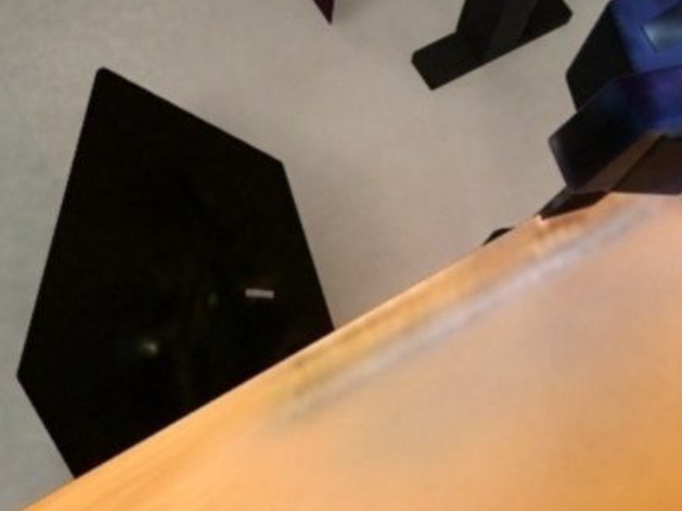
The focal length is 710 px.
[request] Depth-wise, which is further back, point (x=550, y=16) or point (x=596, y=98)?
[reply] Point (x=550, y=16).
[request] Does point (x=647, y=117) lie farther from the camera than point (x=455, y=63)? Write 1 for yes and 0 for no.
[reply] 0
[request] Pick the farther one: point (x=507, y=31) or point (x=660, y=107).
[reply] Point (x=507, y=31).
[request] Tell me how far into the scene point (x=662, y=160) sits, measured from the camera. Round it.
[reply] 19 centimetres.
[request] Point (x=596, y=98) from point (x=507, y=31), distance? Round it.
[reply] 89 centimetres.
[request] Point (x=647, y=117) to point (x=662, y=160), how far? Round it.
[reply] 2 centimetres.
